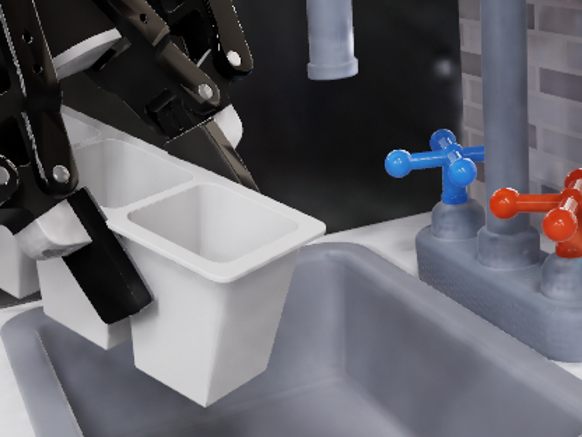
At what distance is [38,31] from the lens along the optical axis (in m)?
0.308

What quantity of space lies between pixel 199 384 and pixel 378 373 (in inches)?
7.92

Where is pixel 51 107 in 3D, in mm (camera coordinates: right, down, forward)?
(-67, -31, 306)

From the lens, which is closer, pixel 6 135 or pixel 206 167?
pixel 6 135

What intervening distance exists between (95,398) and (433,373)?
0.168m

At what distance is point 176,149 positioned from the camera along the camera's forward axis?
354mm

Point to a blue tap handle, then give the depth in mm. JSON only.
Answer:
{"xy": [459, 167], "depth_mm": 447}

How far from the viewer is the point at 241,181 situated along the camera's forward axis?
13.63 inches

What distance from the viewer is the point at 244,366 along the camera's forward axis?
0.332m

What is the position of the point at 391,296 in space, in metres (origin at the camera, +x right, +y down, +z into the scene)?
(0.046, 0.036, 0.486)

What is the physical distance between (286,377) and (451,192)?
0.138 metres

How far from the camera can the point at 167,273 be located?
309mm

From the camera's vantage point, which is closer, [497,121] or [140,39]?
[140,39]

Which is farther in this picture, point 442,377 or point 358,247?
point 358,247

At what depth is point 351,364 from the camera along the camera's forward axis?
53.8 cm

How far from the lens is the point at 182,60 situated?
34.2 cm

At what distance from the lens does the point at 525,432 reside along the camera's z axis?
389mm

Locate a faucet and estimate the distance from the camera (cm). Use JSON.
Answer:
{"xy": [497, 32], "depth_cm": 41.1}

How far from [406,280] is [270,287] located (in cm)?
18.0
